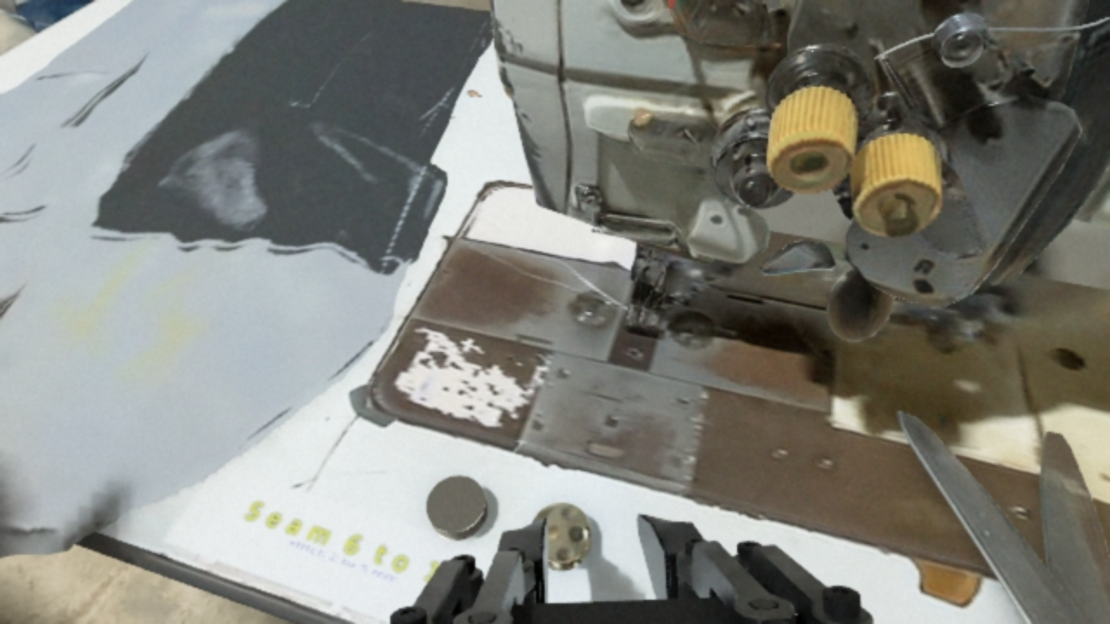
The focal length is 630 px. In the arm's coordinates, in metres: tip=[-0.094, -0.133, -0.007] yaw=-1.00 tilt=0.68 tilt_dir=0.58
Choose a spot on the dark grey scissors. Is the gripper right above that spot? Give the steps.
Dark grey scissors: pixel (1074, 552)
Spot straight below the gripper: (592, 557)
Error right in the image ≈ 0.184 m
Error up in the image ≈ -0.010 m
Image right, in the arm's axes = (cos(yaw), sin(yaw)) = (cos(-1.00), sin(-1.00)) = (0.540, -0.841)
Image up, in the arm's axes = (-sin(yaw), cos(yaw)) = (0.841, 0.540)
Move = error right × image right + error up × image up = 0.184 × (0.540, -0.841) + (-0.010) × (0.841, 0.540) = (0.091, -0.160) m
New position = tip + move = (-0.094, -0.133) + (0.091, -0.160) = (-0.003, -0.293) m
Length of the move = √(0.091² + (-0.160)²) = 0.184 m
Lined up (within 0.02 m)? 0.184 ≥ 0.02, so no
